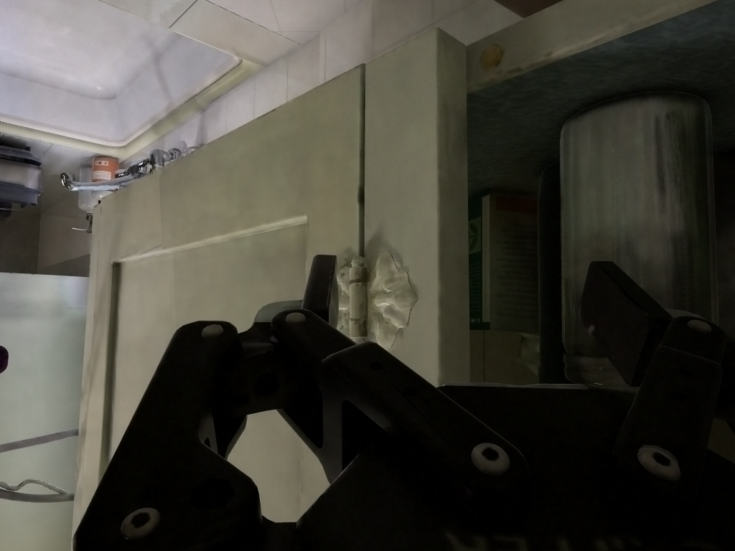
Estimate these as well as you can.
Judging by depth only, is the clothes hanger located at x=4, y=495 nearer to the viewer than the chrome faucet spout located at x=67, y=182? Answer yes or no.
Yes.

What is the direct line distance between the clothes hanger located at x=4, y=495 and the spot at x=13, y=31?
107.6 cm.

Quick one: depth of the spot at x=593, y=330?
15.7 cm.

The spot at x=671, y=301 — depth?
21.7 cm.

